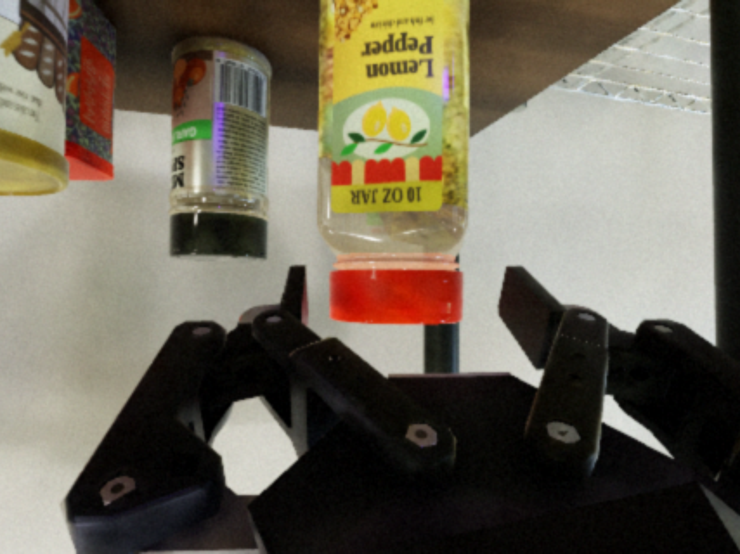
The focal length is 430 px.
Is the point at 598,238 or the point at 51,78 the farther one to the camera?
the point at 598,238

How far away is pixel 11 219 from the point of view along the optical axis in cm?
38.0

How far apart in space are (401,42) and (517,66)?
0.456ft

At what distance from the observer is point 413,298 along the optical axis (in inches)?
5.98

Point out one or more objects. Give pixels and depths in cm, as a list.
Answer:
- spice bottle [220,168]: 22.2 cm
- seasoning bottle [409,64]: 15.2 cm

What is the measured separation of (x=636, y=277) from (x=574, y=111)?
24.3 centimetres

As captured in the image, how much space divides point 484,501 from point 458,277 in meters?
0.102

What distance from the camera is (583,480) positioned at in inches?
2.96

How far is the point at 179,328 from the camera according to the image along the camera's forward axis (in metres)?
0.110

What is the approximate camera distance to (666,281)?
626 mm

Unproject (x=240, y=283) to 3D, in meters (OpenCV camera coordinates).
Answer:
(-0.137, 0.006, 0.444)

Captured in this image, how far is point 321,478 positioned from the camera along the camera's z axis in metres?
0.074

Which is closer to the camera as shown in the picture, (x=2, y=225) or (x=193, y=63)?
(x=193, y=63)

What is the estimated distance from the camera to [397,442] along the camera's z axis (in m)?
0.073

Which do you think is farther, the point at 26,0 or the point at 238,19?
the point at 238,19

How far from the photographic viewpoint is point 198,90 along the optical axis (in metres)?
0.222

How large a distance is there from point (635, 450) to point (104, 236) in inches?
17.70

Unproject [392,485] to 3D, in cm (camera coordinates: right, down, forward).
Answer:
(0.4, 3.5, 7.2)
